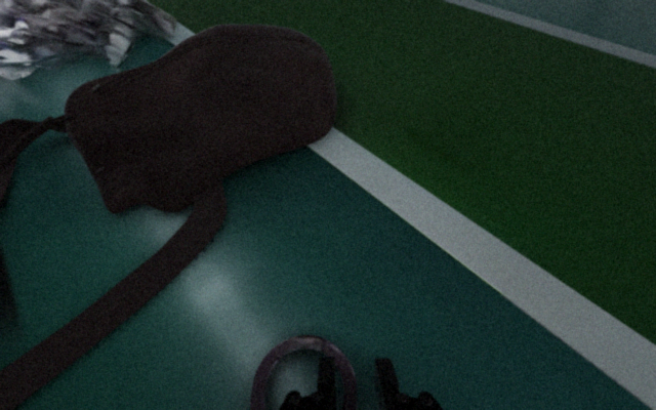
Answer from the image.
1. Estimate the distance between the fingertips and the brown bag at (183, 115). Use millimetres.
~224 mm
2. What move do the gripper fingers need, in their own frame, to reach the surface at (243, 97)? Use millimetres.
Left 85 mm, then up 155 mm, then forward 122 mm
3. To line the hand up with the surface at (429, 49), how far left or right, and how far up or down? Use millimetres.
Right 128 mm, then up 249 mm
4. How distant is the surface at (252, 79) from the gripper fingertips? Use millimetres.
~234 mm
5. Given the gripper's current pointing direction, how far ahead of the fingertips is the surface at (429, 49)? Use millimetres.
~324 mm
